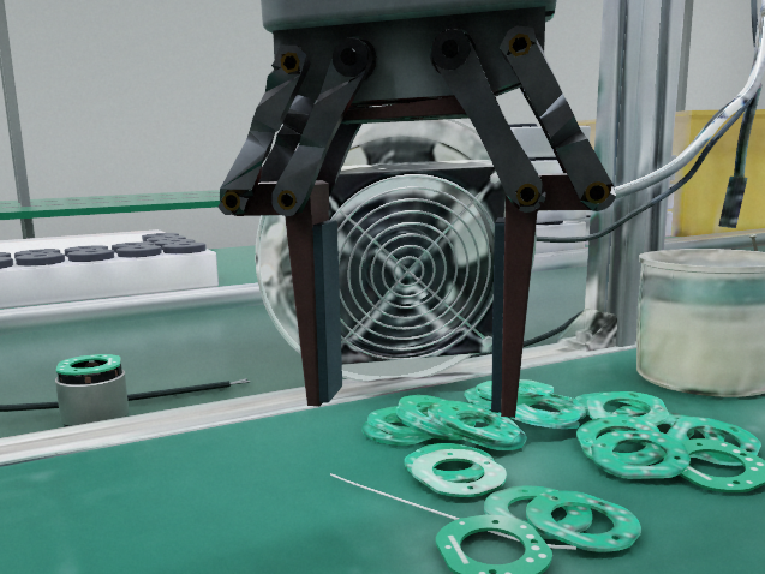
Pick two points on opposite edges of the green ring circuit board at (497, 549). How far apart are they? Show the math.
True size ≈ 4.2 cm
Endpoints: (438, 549), (551, 549)
Apparent size = 551 - 438 = 113 px
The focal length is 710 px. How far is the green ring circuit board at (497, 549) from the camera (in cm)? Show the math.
Depth = focal length · true size / apparent size = 710 · 4.2 / 113 = 26.4 cm
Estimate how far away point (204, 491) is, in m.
0.34
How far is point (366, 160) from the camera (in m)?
0.43
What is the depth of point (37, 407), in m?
0.50
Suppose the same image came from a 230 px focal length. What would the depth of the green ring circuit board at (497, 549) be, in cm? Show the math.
Depth = focal length · true size / apparent size = 230 · 4.2 / 113 = 8.5 cm
